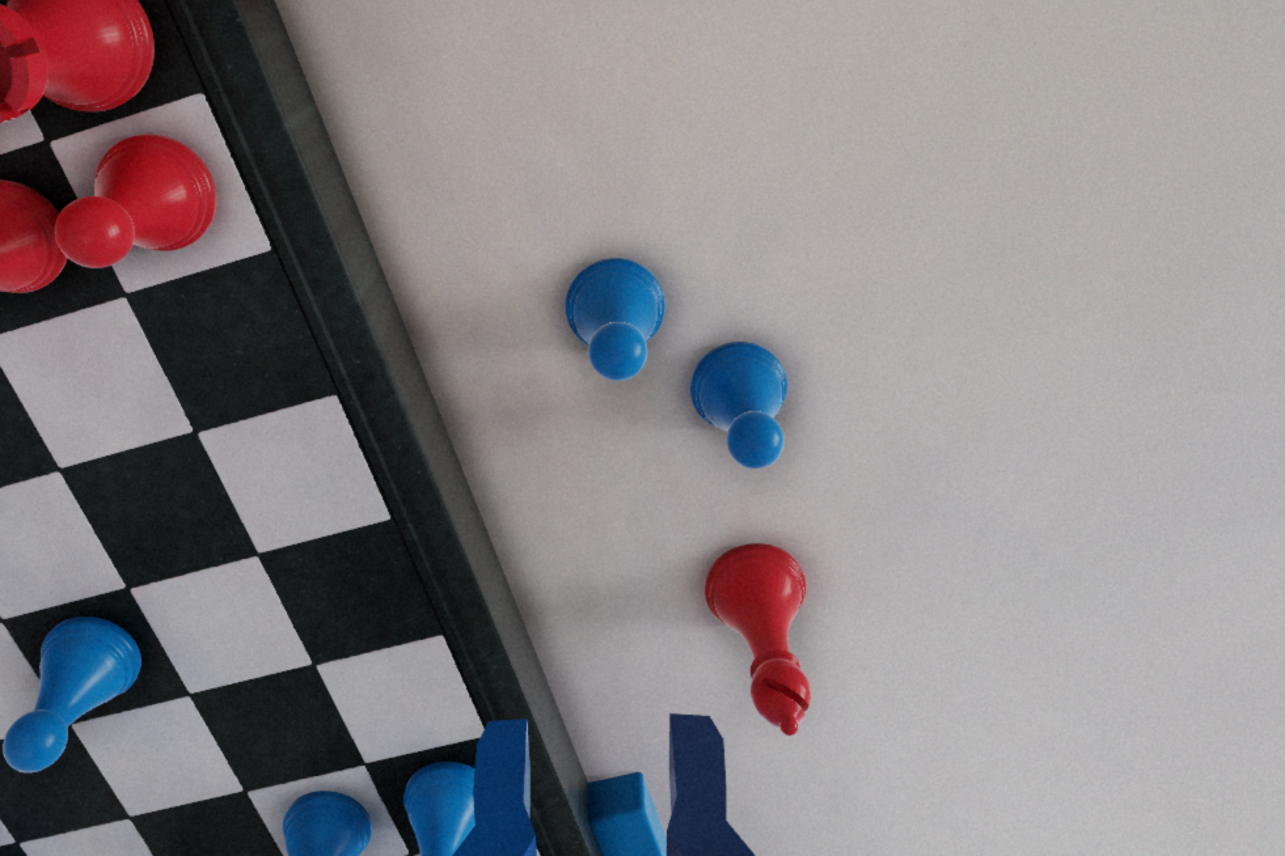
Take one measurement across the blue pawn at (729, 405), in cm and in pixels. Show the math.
Real size ~ 1.4 cm
Endpoints: (692, 405), (783, 405)
Size in the image = 783 - 692 = 91 px
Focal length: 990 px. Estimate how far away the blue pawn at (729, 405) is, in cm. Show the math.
Distance from the camera = focal length * real size / size in the image = 990 * 1.4 / 91 = 15.2 cm
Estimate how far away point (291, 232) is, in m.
0.130
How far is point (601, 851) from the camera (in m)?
0.182
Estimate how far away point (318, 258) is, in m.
0.132
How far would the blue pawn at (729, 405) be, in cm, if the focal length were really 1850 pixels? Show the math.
Distance from the camera = focal length * real size / size in the image = 1850 * 1.4 / 91 = 28.5 cm
